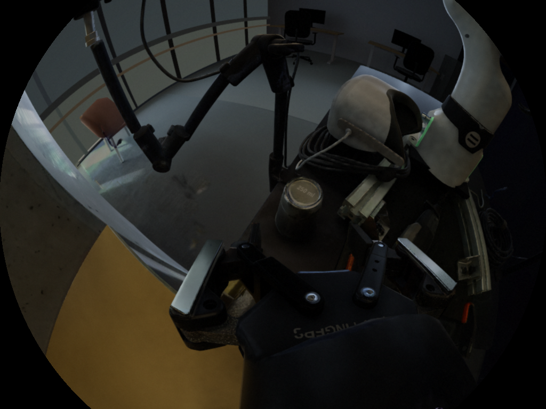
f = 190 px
1. Judge whether the metal cup @ [300, 203] lies more than 40 cm away from the camera. True or false?
false
2. Relative to the point at [254, 231], how far back does the point at [341, 245] sit?
12.6 cm
3. How much farther than the dark grey cylinder @ [417, 230] is the point at [403, 139] from the camera?
10.8 cm
4. How far would I have to move to get from the dark grey cylinder @ [417, 230] to the point at [254, 231] in a straight line?
24.1 cm
5. The point at [291, 248] closer than 12 cm to the lens? True or false?
false
